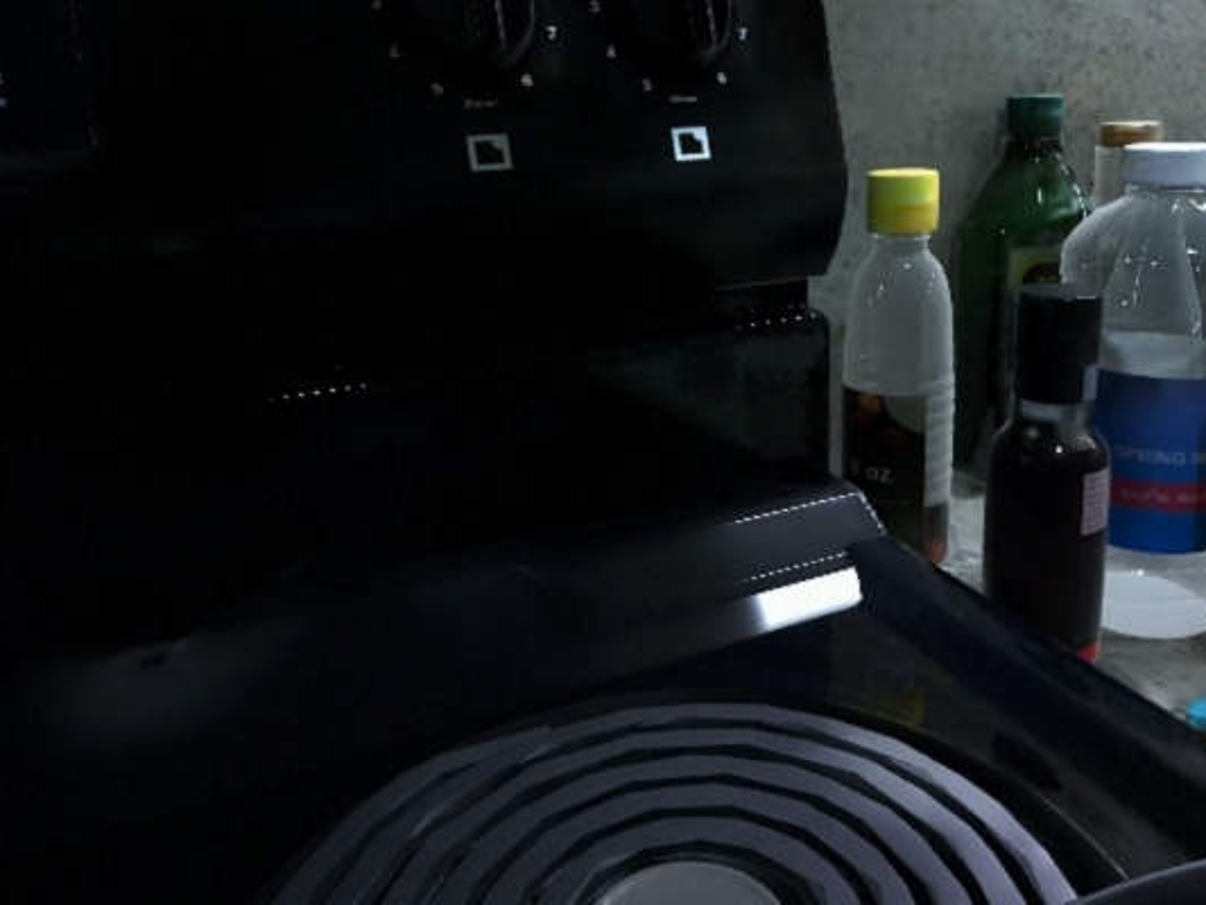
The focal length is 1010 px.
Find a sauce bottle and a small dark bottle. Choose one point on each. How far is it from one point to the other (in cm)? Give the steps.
Sauce bottle: pixel (906, 347), depth ≈ 47.5 cm
Small dark bottle: pixel (1032, 539), depth ≈ 40.2 cm
Offset in the image plane ≈ 8.6 cm
Depth offset = 47.5 − 40.2 = 7.3 cm
Straight-line distance = √(offset in the image plane² + depth offset²) = √(8.6² + 7.3²) = 11.3 cm
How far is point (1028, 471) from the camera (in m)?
0.397
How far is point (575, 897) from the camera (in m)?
0.233
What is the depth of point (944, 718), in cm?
31.5
